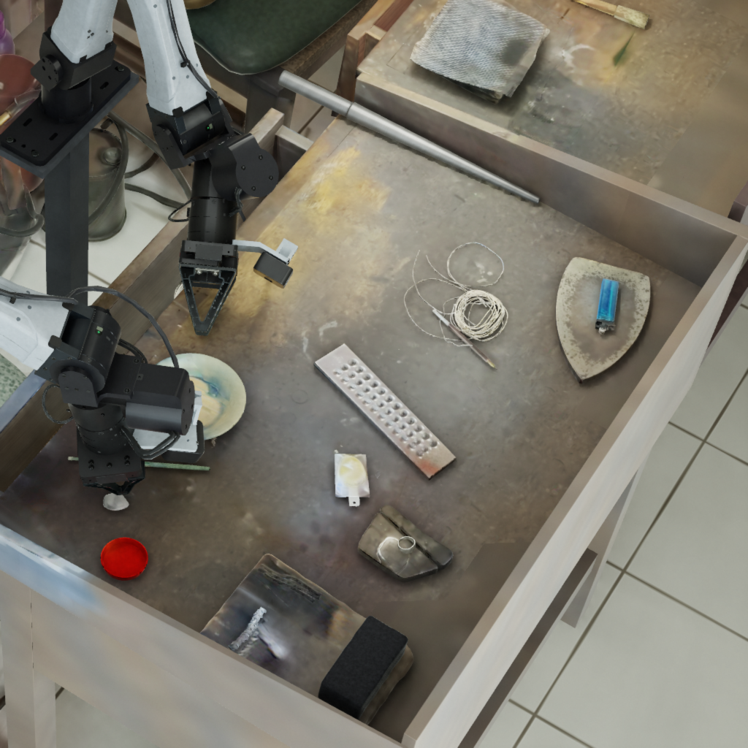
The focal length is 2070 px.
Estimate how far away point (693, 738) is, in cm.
314.3
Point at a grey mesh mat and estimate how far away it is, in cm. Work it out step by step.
Location: (510, 39)
Edges: (433, 21), (533, 62)
Size in the image = sqrt((533 - 433)^2 + (62 - 21)^2) = 108 px
Physical size: about 14.5 cm
Distance = focal length * physical size / size in the image = 2070 * 14.5 / 108 = 277.9 cm
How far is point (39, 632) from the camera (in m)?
2.34
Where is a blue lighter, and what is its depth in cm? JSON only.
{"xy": [608, 306], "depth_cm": 254.6}
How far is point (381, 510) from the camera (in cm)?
234.6
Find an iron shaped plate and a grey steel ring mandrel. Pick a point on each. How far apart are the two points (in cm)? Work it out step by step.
Iron shaped plate: pixel (603, 353), depth: about 251.5 cm
Grey steel ring mandrel: pixel (436, 150), depth: about 266.9 cm
Gap in the image plane: about 32.8 cm
Depth gap = 266.9 - 251.5 = 15.4 cm
Total distance = sqrt(gap in the image plane^2 + depth gap^2) = sqrt(32.8^2 + 15.4^2) = 36.2 cm
